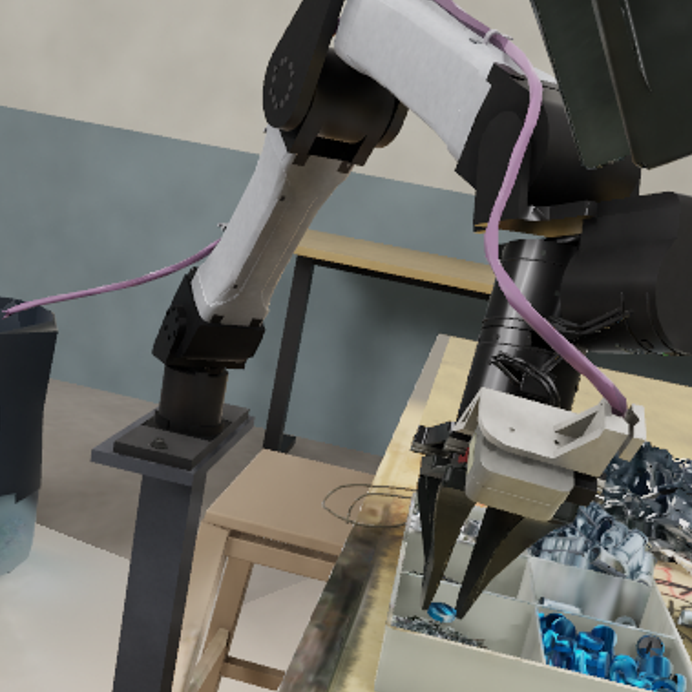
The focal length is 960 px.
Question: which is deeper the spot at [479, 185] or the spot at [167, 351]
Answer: spot at [167, 351]

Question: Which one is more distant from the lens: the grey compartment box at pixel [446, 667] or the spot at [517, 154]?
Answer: grey compartment box at pixel [446, 667]

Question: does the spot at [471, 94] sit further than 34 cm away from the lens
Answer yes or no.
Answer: Yes.

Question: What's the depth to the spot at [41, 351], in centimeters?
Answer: 227.5

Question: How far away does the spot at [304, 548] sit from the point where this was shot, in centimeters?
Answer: 148.4

